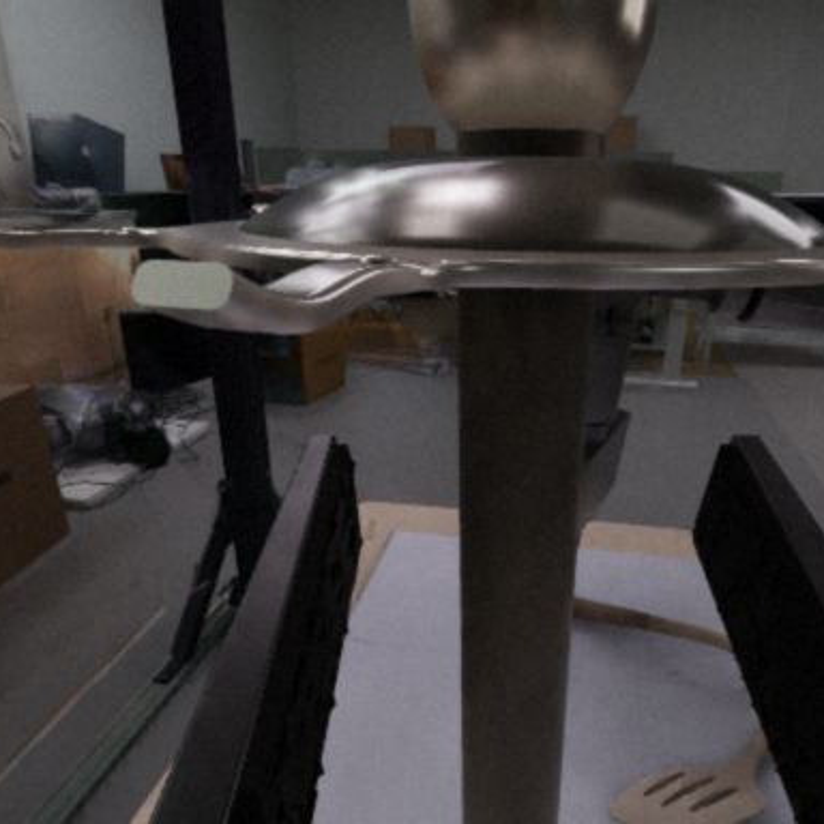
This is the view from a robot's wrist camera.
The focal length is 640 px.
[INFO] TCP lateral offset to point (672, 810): right by 111 millimeters
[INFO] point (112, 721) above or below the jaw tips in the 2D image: below
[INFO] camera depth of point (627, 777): 449 millimeters
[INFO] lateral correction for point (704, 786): right
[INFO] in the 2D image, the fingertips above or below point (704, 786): above
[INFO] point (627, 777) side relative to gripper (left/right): right
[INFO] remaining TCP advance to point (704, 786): 111 millimeters
